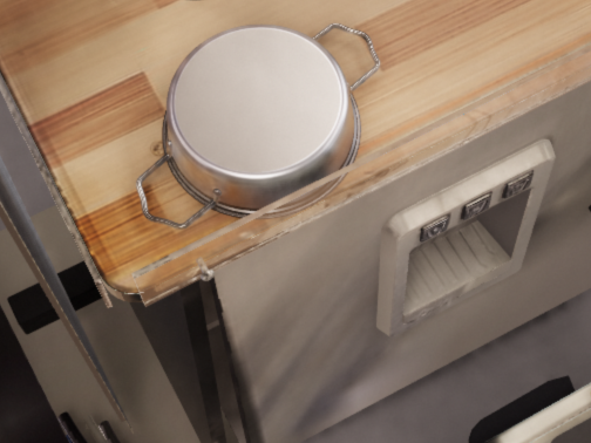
Need to know the nearer one: the point at (74, 295) or the silver metal pot at (242, 142). -> The silver metal pot at (242, 142)
Report the depth value at the point at (350, 355). -> Approximately 92.8 centimeters
is the point at (282, 141) closer than 30 centimeters to the camera
Yes or no? -> No
Tell me how far into the scene the point at (305, 133) sits, measured from the camera. -> Approximately 59.3 centimeters
